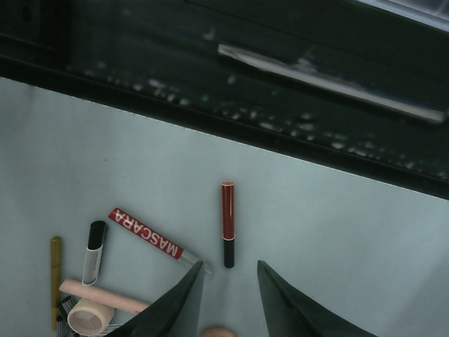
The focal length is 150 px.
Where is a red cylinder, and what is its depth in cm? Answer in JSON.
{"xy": [141, 229], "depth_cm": 17.3}
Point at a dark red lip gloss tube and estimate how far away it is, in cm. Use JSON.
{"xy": [228, 220], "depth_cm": 16.5}
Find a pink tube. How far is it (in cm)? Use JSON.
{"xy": [117, 304], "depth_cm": 19.8}
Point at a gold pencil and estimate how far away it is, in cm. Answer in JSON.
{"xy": [58, 255], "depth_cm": 19.1}
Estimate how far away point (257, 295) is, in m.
0.208
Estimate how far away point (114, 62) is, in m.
0.146
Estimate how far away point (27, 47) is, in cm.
14.4
